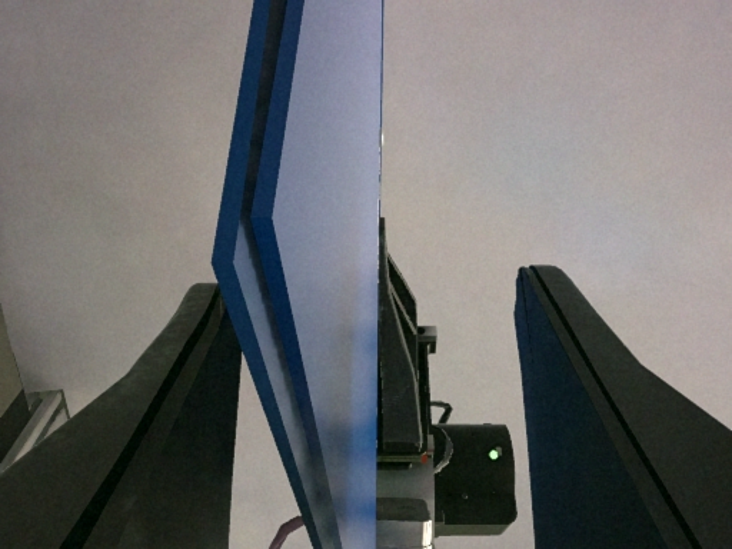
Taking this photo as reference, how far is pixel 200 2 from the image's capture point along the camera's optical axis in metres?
0.575

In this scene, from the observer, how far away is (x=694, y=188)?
667mm

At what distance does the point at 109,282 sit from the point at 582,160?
1.477ft

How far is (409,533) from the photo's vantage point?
0.332 m

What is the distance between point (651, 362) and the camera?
731 mm

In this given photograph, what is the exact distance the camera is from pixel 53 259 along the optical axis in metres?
0.640

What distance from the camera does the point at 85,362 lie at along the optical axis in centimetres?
67.8

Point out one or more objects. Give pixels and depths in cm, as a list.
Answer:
- blue folder (316, 345): 5.2 cm

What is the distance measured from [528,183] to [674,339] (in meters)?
0.235

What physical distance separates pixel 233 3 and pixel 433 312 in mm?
332

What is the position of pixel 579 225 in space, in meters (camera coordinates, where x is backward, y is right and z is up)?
(-0.671, 0.203, 0.047)

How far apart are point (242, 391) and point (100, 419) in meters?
0.647

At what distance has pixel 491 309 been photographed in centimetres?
69.4

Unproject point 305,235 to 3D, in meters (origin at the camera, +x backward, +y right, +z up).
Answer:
(-0.044, -0.004, 0.002)

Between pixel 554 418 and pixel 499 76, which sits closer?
pixel 554 418

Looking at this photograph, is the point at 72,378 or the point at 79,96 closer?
the point at 79,96

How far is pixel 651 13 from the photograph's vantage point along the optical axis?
23.91 inches

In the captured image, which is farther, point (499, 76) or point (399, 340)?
point (499, 76)
